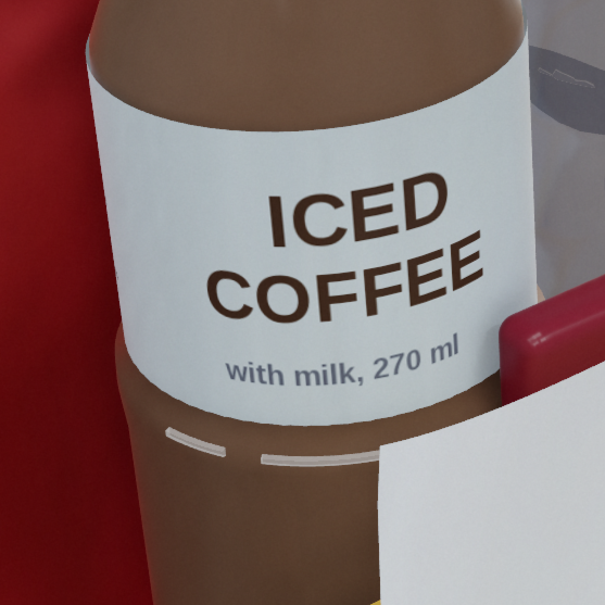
Query: Please compute the straight-line distance between the point at <203, 550> and the point at <467, 400>. I need it in centimetres. Reply in plain English.
Result: Roughly 4.3 centimeters.
Query: Tell me the distance from the viewpoint to the point at <262, 326>. I need it in centimetres. Reply in plain English.
Result: Somewhere near 31.4 centimeters.
Query: Camera-to-point at <203, 550> range? I need it in centimetres. Reply in plain English.
Result: About 33.8 centimeters.
